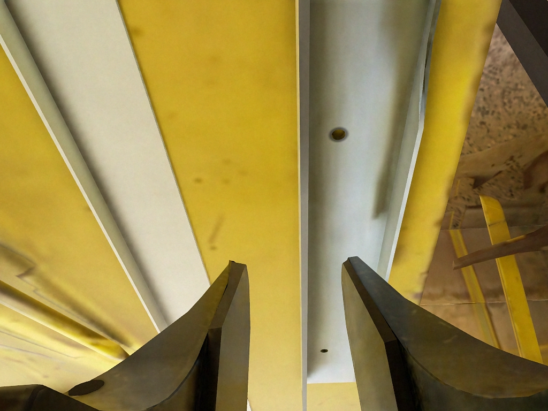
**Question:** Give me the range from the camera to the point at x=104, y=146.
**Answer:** Approximately 16 cm.

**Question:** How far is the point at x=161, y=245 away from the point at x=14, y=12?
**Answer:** Approximately 10 cm.

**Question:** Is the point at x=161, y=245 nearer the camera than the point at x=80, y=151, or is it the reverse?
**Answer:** The point at x=80, y=151.

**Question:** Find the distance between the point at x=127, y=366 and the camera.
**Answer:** Approximately 8 cm.

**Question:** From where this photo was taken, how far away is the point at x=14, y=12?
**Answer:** Approximately 13 cm.

